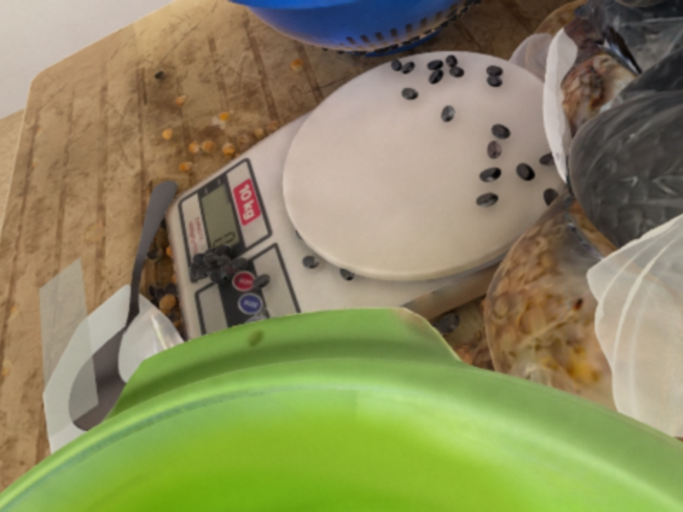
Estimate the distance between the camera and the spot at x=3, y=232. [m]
Around 0.387 m.
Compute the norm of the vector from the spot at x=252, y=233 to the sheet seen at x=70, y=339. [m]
Around 0.107 m.
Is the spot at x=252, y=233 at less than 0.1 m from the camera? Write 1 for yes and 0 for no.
0
